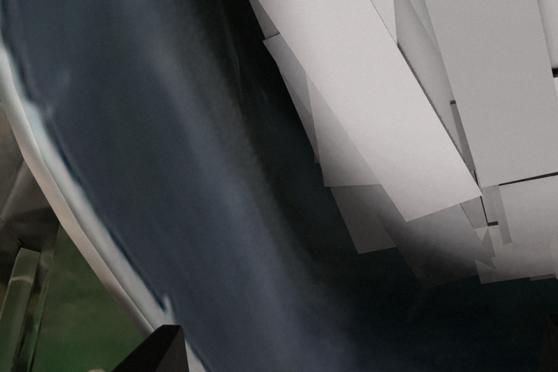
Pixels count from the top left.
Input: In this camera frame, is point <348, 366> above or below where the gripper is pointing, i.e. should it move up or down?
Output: down
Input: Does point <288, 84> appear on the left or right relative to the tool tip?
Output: left
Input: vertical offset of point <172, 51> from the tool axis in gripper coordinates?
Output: down by 0.014 m
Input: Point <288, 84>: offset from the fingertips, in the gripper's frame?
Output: left by 0.027 m, down by 0.054 m, forward by 0.194 m
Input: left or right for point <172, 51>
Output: left
